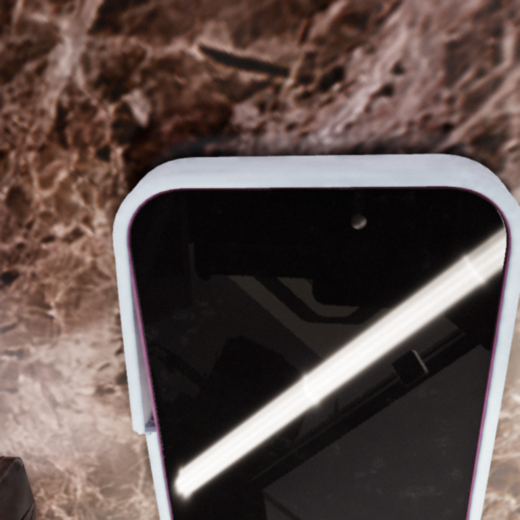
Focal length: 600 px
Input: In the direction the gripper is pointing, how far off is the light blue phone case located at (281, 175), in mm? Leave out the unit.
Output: 32
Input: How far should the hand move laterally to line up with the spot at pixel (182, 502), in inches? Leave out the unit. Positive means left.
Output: +1.0
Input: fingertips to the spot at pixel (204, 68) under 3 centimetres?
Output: no
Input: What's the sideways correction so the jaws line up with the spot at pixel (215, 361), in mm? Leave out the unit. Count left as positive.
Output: +17
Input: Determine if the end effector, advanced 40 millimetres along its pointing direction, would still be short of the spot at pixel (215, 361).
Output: no
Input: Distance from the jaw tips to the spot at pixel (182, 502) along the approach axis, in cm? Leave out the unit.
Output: 2.6
